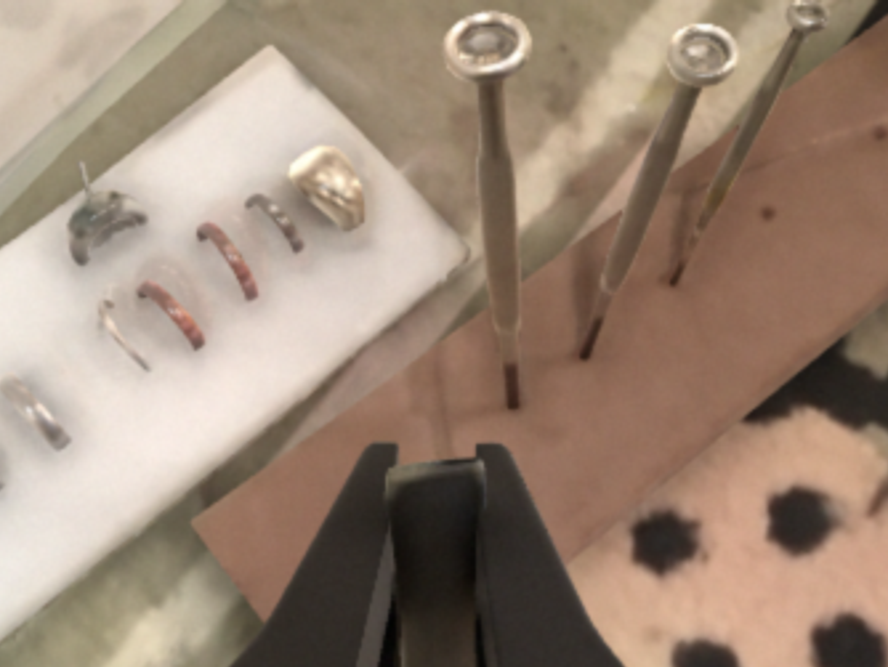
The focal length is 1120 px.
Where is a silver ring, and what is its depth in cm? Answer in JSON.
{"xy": [120, 203], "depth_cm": 26.5}
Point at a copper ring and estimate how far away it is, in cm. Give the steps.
Position in the image: (176, 317)
Endpoints: (141, 282), (204, 342)
Apparent span = √((204 - 141)² + (342 - 282)²) = 87 px
Real span ≈ 2.0 cm
Depth = focal length × real span / apparent span = 1120 × 2.0 / 87 = 25.7 cm
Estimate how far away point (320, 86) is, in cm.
30.9
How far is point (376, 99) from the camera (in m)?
0.308
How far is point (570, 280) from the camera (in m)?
0.266
